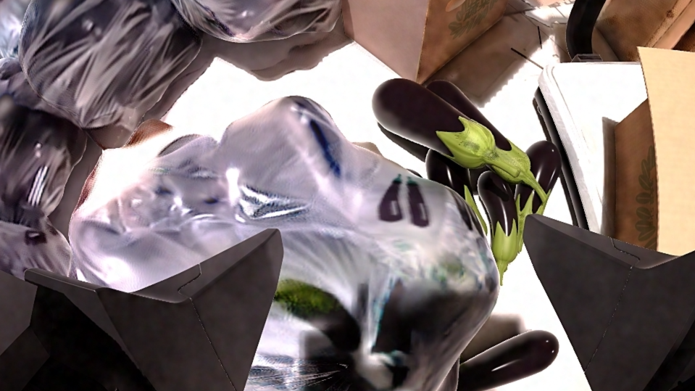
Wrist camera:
Operator: Straight-line distance, gripper fingertips to the eggplant at <398, 116>? [centimeters] No need to be exact.
Robot: 35 centimetres.
Operator: The small eggplant at <498, 200>, left or right of the fingertips, and how much? [centimeters] No need to be exact.
Robot: Right: 16 centimetres.
Operator: Is the spot at pixel <424, 368> at a distance of less than 6 centimetres from the tips of the gripper fingers? Reply YES or NO.
Robot: NO.
